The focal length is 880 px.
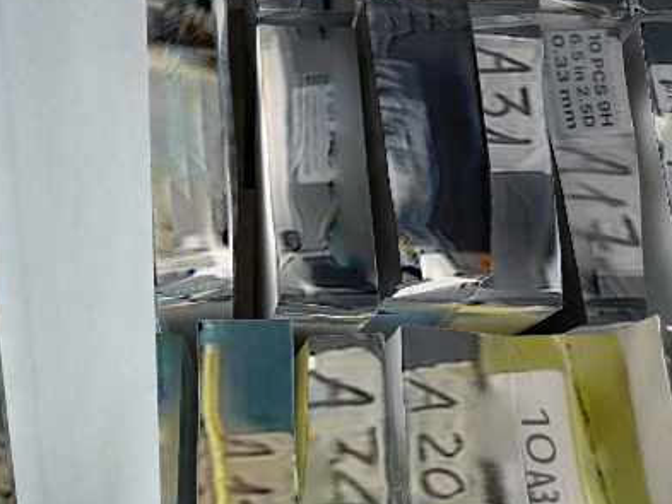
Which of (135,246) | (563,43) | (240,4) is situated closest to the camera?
(135,246)

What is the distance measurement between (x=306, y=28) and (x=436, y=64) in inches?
1.79

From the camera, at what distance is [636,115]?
298mm

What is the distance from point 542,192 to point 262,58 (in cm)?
9.7

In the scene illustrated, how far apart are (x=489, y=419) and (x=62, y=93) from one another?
21.6 cm

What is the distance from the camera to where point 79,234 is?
0.073 metres

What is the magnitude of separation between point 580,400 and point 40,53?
0.768 feet

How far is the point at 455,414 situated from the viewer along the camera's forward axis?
0.263 m

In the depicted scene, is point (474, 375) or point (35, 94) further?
point (474, 375)

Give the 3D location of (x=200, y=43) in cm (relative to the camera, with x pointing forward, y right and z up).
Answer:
(25.6, -4.0, 6.2)

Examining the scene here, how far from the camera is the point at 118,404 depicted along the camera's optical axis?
10.2cm

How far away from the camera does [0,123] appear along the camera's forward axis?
0.160 ft

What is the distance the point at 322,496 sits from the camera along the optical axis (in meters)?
0.253

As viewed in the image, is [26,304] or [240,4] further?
[240,4]

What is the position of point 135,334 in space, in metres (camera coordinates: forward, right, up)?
(0.120, -0.027, -0.011)

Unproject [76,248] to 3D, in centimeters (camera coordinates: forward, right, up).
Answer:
(7.2, -2.2, 0.0)

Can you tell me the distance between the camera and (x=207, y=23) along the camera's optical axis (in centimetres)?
25.8

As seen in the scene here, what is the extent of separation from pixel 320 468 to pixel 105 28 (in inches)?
7.47

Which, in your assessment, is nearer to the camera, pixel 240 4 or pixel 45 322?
pixel 45 322

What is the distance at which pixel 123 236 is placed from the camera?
10.4 cm

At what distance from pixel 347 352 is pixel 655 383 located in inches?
3.35

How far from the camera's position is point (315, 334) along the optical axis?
0.308m

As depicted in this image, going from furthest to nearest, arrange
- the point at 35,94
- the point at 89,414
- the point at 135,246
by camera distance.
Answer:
the point at 135,246
the point at 89,414
the point at 35,94
